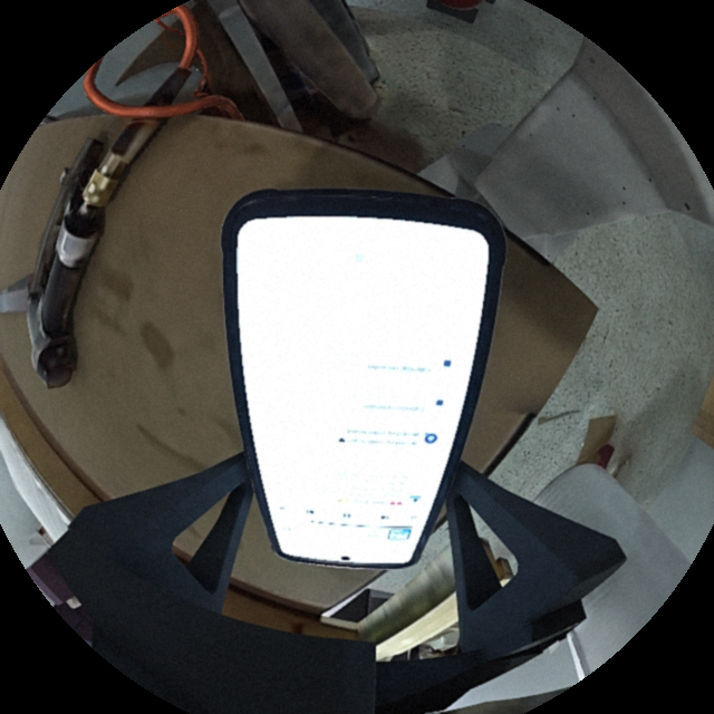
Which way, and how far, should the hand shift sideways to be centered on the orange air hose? 4.5 in left
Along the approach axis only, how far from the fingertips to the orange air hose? ~4.9 in
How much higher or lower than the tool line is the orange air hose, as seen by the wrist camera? 9.2 in up
